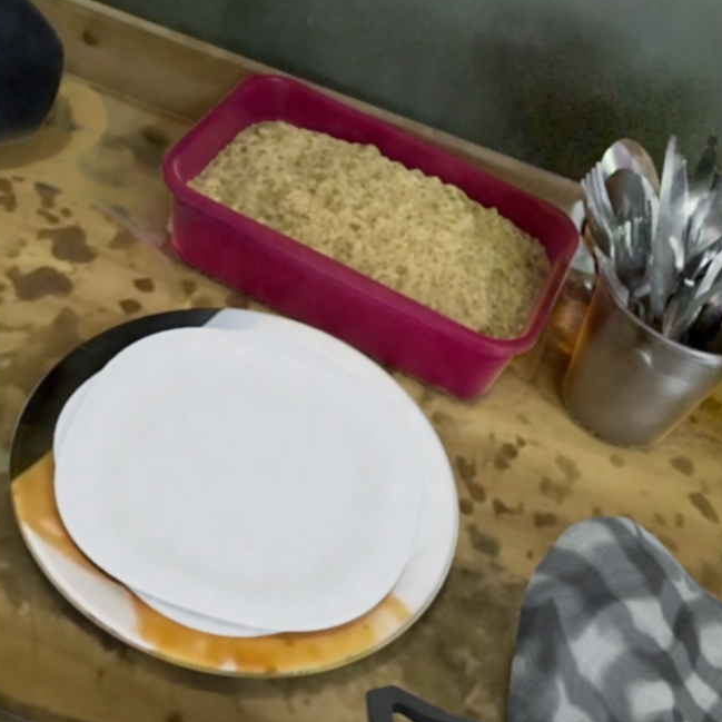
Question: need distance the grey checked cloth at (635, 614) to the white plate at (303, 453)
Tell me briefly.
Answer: Somewhere around 217 millimetres.

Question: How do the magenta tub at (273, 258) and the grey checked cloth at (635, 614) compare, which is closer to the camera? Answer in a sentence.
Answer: The closer one is the grey checked cloth.

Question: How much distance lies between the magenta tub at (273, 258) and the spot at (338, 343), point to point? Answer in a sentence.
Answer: I'd say 74 millimetres.

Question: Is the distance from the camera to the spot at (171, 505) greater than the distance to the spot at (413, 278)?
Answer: no

